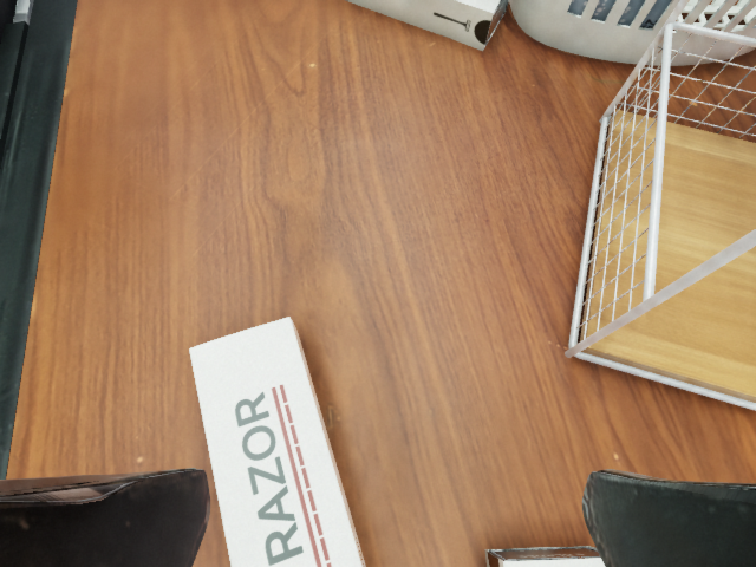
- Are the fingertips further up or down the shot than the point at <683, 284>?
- Down
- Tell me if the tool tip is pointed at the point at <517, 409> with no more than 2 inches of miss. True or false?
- False
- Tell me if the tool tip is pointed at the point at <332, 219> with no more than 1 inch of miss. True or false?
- False
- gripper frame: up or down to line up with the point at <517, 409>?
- Down
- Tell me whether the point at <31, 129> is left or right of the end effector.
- Left
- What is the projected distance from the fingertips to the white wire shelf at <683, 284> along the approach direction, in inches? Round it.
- 4 inches
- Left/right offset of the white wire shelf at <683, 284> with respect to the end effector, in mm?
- 116 millimeters right
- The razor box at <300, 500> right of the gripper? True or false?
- False
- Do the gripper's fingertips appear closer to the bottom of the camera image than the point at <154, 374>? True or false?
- True
